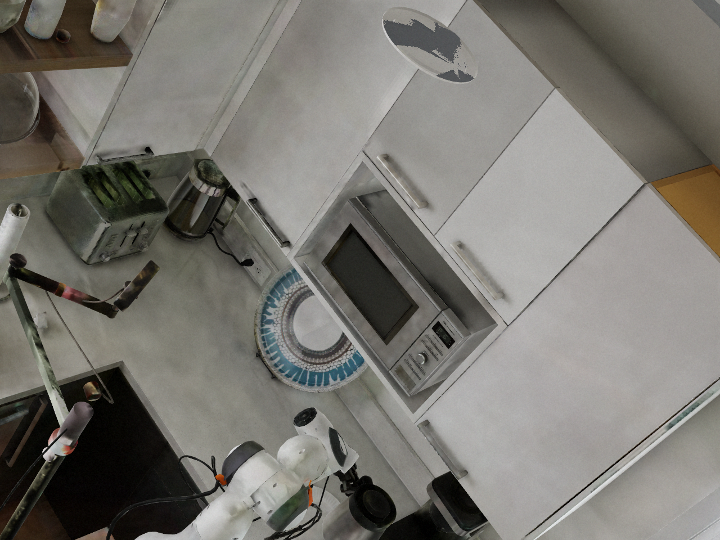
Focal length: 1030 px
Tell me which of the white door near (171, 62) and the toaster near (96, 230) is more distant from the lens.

The toaster is further away.

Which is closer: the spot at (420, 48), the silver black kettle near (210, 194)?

Going with the spot at (420, 48).

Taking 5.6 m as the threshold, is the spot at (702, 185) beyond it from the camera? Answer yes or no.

No.

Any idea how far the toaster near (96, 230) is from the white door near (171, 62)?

Around 0.70 m, point to point.

